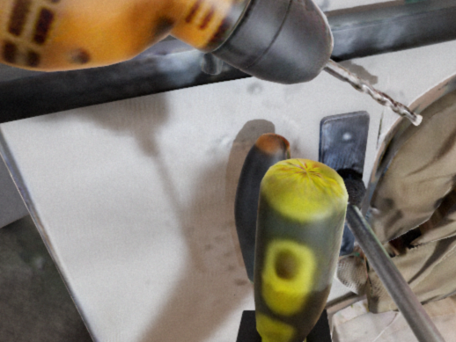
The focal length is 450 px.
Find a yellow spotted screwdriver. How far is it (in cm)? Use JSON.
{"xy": [302, 209], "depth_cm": 9.4}
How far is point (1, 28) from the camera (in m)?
0.137
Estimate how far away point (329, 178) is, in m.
0.100
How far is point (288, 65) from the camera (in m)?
0.181
